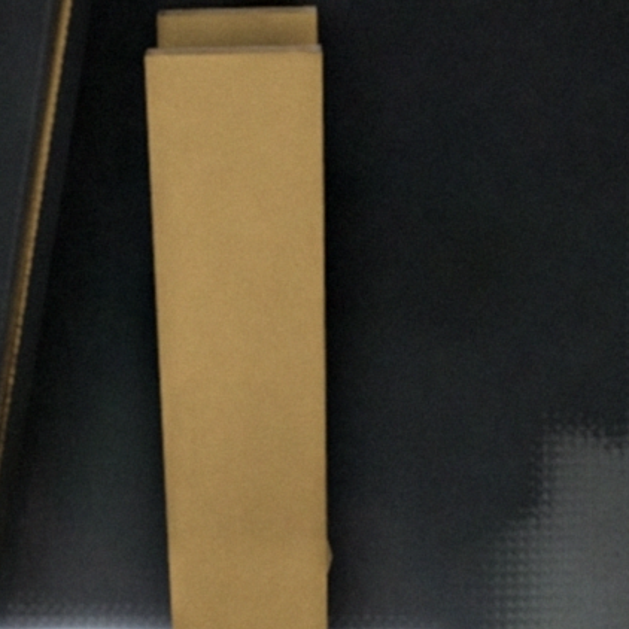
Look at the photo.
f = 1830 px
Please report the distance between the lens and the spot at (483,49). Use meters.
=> Around 0.125 meters.
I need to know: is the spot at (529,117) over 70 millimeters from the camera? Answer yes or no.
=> Yes.
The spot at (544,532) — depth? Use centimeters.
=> Around 13.7 centimeters.
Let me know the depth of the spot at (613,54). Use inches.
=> Around 4.9 inches.
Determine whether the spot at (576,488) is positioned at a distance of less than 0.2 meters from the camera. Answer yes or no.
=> Yes.
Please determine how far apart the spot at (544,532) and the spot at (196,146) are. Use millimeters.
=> Around 45 millimeters.
